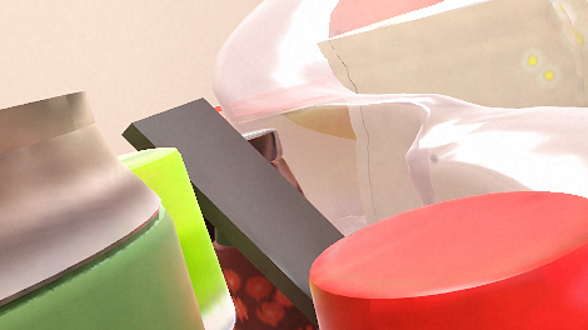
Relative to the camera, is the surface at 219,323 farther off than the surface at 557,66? No.
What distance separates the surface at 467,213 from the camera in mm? 124
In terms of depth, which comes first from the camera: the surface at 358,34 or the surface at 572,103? surface at 572,103
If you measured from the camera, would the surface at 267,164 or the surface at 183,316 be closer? surface at 183,316
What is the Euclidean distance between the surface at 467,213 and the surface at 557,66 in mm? 201
